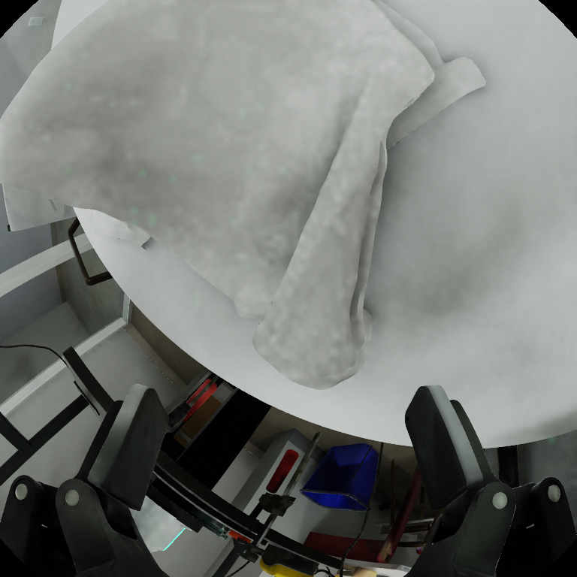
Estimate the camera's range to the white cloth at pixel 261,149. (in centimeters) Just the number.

10.1

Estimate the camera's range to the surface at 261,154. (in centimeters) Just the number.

10.3

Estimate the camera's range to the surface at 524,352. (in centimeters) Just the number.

10.9

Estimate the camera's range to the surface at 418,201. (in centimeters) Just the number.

10.9

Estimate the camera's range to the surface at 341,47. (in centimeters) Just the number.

7.1

